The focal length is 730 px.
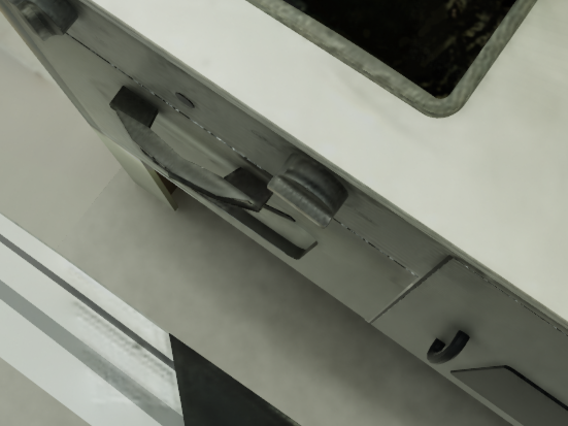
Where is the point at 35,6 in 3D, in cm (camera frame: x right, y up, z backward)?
(-13.5, 11.2, -40.3)

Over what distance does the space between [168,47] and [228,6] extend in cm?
3.5

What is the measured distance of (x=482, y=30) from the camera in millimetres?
339

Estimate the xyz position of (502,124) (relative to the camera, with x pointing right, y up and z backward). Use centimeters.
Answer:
(10.0, 4.0, -33.3)

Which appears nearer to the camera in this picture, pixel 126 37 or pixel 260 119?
pixel 260 119

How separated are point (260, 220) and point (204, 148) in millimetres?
203

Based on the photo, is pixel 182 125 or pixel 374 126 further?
pixel 182 125

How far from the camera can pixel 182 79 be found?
39.7cm

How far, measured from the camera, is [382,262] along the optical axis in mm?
464

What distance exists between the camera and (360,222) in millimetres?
417

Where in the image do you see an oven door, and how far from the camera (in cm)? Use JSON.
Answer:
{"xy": [185, 154], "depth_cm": 58.1}

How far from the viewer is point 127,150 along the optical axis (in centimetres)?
77.8

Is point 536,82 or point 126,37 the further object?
point 126,37

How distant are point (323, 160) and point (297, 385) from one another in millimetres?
684

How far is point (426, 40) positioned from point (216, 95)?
0.111 metres

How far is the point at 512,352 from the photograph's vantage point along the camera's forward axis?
45.3 cm

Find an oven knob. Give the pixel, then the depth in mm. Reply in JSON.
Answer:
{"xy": [324, 193], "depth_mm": 369}

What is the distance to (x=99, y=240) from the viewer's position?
1.018 m

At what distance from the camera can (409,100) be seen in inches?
13.10
